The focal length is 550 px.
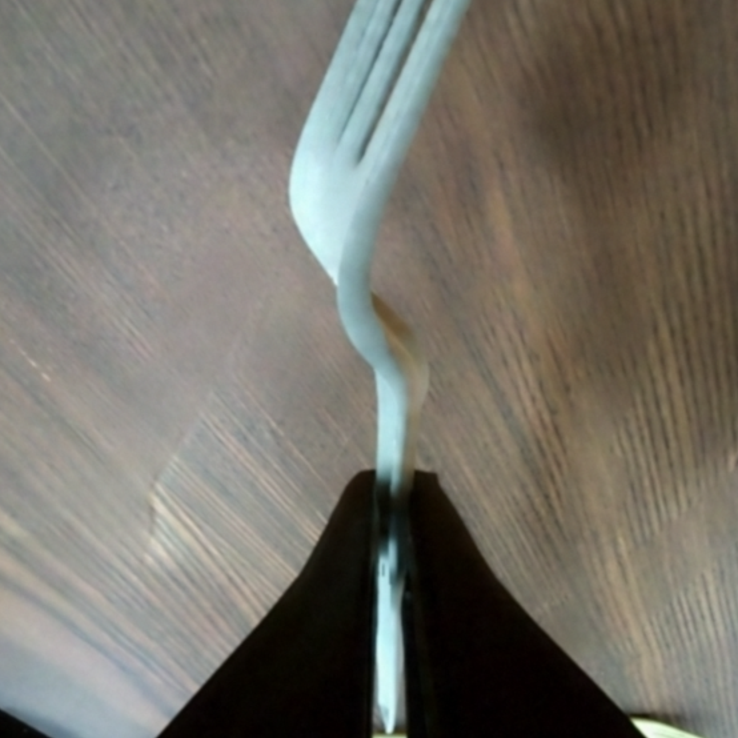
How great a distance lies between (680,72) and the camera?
9.7cm

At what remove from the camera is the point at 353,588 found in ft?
0.20

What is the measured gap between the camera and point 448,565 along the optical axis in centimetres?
6.6

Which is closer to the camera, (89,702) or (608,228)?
(608,228)

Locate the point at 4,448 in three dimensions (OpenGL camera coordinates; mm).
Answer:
(-121, -26, -179)

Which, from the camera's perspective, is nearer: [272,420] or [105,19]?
[105,19]

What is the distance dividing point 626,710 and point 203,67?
29.0 centimetres

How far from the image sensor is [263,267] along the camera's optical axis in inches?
5.06

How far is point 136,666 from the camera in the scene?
0.27 meters

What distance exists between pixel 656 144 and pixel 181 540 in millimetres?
188

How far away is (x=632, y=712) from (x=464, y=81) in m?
0.27

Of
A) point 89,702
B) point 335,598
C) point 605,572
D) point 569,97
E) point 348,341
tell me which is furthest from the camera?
point 89,702

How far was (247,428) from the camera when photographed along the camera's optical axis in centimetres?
16.2

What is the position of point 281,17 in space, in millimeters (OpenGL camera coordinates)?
(-16, 63, -98)

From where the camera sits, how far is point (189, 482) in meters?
0.18

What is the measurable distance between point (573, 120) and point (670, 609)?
17.3 centimetres

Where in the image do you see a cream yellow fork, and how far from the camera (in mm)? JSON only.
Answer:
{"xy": [670, 736], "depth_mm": 240}

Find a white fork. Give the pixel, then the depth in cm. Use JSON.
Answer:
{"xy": [349, 101], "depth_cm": 5.3}

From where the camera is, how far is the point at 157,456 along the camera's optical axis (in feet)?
0.57
